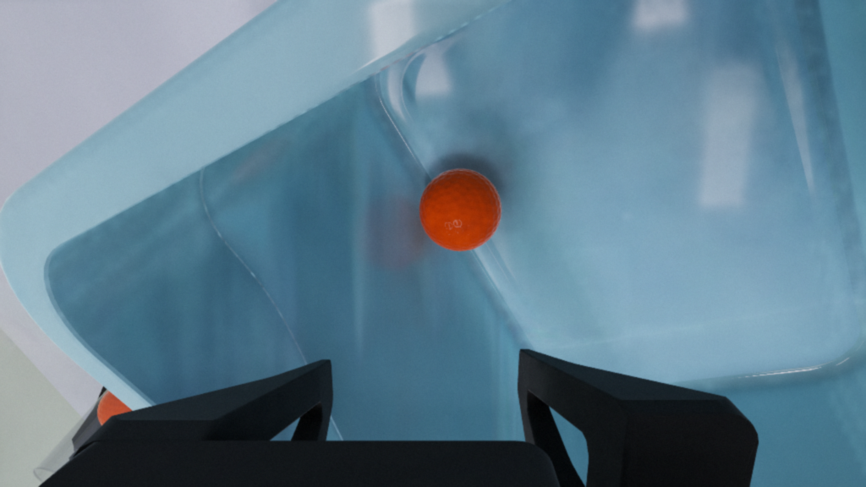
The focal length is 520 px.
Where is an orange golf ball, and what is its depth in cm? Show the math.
Pixel: (471, 198)
Endpoints: (419, 210), (501, 210)
Span in the image = 501 - 419 = 82 px
Real span ≈ 4.2 cm
Depth = focal length × real span / span in the image = 520 × 4.2 / 82 = 26.6 cm
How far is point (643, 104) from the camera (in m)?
0.237
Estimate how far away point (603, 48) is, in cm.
22.7
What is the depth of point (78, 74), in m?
0.319
